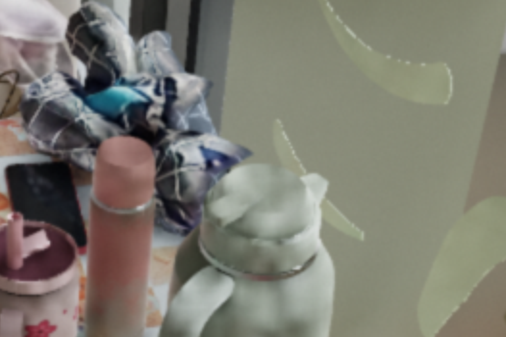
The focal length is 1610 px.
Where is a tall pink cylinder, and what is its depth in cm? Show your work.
Position in the image: (126, 278)
Edge pixels: (86, 268), (149, 273)
Size in pixels = sqrt((149 - 86)^2 + (273 - 268)^2) = 63 px
Real size ≈ 6.4 cm
Depth = focal length * real size / size in pixels = 1610 * 6.4 / 63 = 163.6 cm
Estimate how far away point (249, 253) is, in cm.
137.2
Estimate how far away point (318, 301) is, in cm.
141.9
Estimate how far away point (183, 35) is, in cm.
204.3
